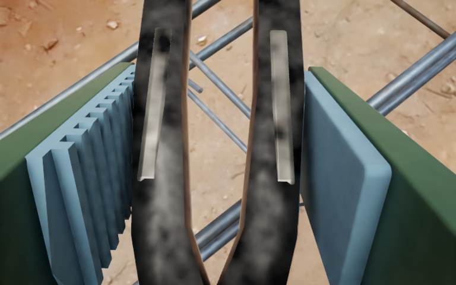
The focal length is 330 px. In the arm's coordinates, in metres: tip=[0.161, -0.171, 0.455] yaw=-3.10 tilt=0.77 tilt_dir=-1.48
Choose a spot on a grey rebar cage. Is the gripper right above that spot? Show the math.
Grey rebar cage: at (405, 79)
Spot straight below the gripper: (238, 220)
Offset right in the picture ≈ 0.102 m
Offset up in the picture ≈ 0.065 m
Picture right, in the arm's axes = (cos(yaw), sin(yaw)) = (cos(-3.10), sin(-3.10)) = (-0.999, -0.042)
Picture up, in the arm's axes = (-sin(yaw), cos(yaw)) = (0.042, -0.999)
Move = offset right · picture right + offset up · picture up = 0.102 · (-0.999, -0.042) + 0.065 · (0.042, -0.999) = (-0.099, -0.069) m
Goal = tip + move = (0.161, -0.171) + (-0.099, -0.069) = (0.062, -0.240) m
Length of the move = √((-0.099)² + (-0.069)²) = 0.121 m
Lined up (within 0.02 m)? 0.121 ≥ 0.02, so no
